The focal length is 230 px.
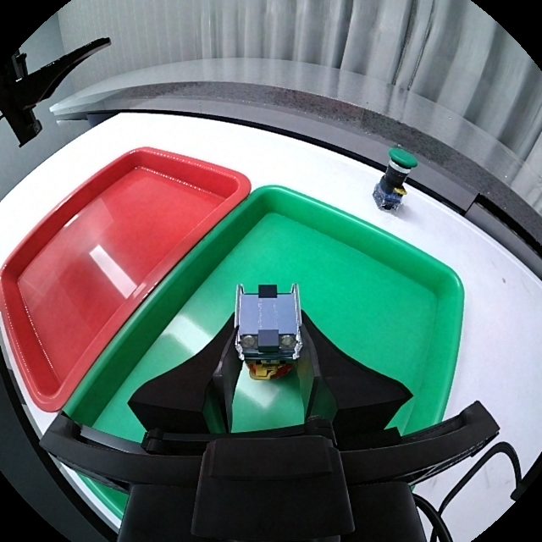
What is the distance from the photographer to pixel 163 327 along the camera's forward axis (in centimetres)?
17.1

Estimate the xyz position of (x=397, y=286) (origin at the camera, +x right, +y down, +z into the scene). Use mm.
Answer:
(124, 15, 205)

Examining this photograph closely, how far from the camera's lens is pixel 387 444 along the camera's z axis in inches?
1.92

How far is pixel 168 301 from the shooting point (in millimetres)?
172

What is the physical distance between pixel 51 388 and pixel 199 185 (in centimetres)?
28.2

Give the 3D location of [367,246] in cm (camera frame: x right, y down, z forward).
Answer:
(9.7, -2.4, 21.9)

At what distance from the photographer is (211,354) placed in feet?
0.247

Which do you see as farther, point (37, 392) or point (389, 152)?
point (389, 152)

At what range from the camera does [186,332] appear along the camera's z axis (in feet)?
0.572

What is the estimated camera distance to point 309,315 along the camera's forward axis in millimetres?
187

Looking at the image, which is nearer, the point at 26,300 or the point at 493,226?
the point at 26,300

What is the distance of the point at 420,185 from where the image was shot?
0.323m

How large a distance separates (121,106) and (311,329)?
3.061ft

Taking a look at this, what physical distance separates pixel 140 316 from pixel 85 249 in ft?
0.509

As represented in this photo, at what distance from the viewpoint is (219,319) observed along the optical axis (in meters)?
0.182

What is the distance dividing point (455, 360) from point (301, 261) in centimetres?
16.7

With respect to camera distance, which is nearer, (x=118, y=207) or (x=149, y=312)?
(x=149, y=312)

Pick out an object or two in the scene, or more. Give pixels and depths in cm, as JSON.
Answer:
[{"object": "green button", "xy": [400, 163], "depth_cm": 21.1}, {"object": "red tray", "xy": [115, 214], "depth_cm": 25.0}]
